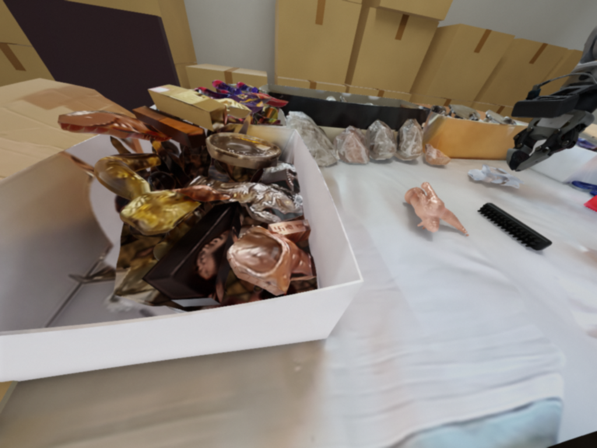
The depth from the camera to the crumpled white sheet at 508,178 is forty-four centimetres.
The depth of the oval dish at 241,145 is twenty-three centimetres.
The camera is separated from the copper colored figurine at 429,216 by twenty-six centimetres.
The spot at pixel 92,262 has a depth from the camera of eighteen centimetres.
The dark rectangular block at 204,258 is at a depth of fourteen centimetres.
